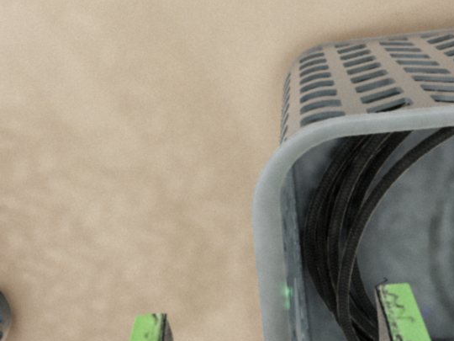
To reach the point at column 161, row 3, how far do I go left or right, up or down, forward or back? Measure in cm. Format: JSON Positive means right and down and forward. -> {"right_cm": -4.3, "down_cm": -6.6, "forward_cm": 12.4}
Tell the distance of the fingers tips to the black coiled cable @ column 319, row 209. Measure in cm. Format: JSON -> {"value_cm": 11.6}
How far to the side of the end effector does the point at column 321, row 144 lie? Measure in cm. Format: JSON Use signs: + is right. -> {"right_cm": 2.5}
